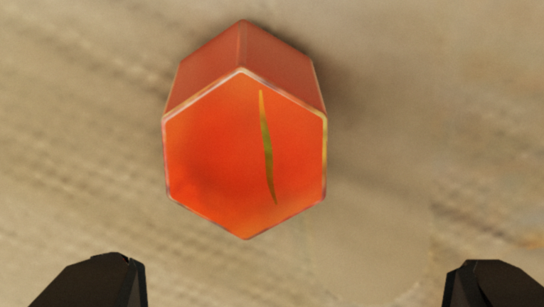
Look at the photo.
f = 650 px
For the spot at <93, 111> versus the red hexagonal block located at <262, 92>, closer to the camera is the red hexagonal block located at <262, 92>.
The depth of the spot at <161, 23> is 175 millimetres.
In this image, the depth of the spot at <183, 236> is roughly 204 millimetres.
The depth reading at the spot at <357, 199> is 200 millimetres.
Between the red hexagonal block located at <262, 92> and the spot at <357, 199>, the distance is 72 millimetres.
